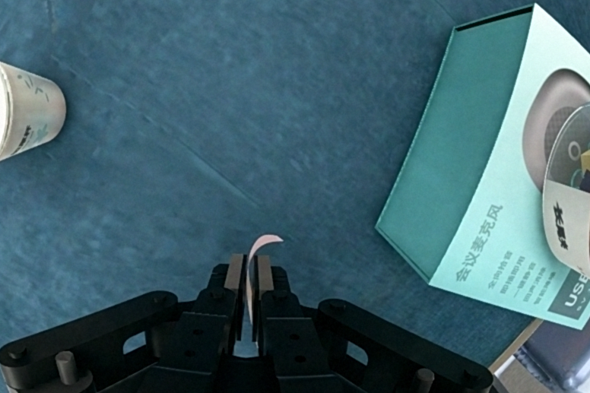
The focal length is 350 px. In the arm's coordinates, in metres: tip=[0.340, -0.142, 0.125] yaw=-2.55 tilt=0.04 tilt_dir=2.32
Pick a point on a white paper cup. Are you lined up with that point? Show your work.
White paper cup: at (29, 106)
Going straight down, the gripper lands at: (252, 212)
Gap right in the image ≈ -0.135 m
Gap up in the image ≈ 0.075 m
Image right, in the arm's axes = (cos(yaw), sin(yaw)) = (cos(-2.55), sin(-2.55)) = (-0.830, -0.558)
Image up, in the arm's axes = (-sin(yaw), cos(yaw)) = (0.558, -0.830)
Move = gap right × image right + gap up × image up = -0.135 × (-0.830, -0.558) + 0.075 × (0.558, -0.830) = (0.154, 0.013) m
Target = tip + move = (0.340, -0.142) + (0.154, 0.013) = (0.494, -0.129) m
Length of the move = √(0.154² + 0.013²) = 0.155 m
Lined up (within 0.02 m)? 0.155 ≥ 0.02, so no
